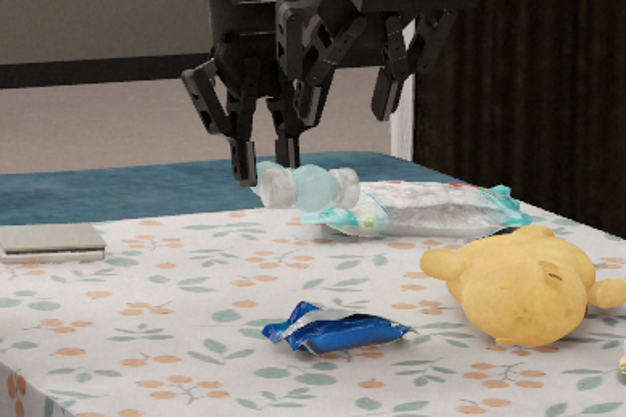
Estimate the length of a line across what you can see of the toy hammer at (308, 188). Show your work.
True span ≈ 8.2 cm
Edges: (257, 184), (360, 192)
Apparent span = √((360 - 257)² + (192 - 184)²) = 103 px
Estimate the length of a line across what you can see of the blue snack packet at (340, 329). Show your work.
True span ≈ 3.5 cm
Edges: (336, 352), (344, 310)
Apparent span = √((344 - 336)² + (352 - 310)²) = 43 px
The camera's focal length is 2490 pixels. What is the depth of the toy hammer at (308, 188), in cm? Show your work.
Distance from the camera = focal length · true span / apparent span = 2490 · 8.2 / 103 = 198.2 cm
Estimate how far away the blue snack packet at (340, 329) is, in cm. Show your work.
Distance from the camera = focal length · true span / apparent span = 2490 · 3.5 / 43 = 202.7 cm
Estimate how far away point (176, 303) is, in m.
2.181
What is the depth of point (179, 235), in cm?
245.3
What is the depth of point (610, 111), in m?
3.056
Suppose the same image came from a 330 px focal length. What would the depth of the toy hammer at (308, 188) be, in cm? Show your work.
Distance from the camera = focal length · true span / apparent span = 330 · 8.2 / 103 = 26.3 cm
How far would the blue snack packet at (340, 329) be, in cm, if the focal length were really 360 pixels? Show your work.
Distance from the camera = focal length · true span / apparent span = 360 · 3.5 / 43 = 29.3 cm
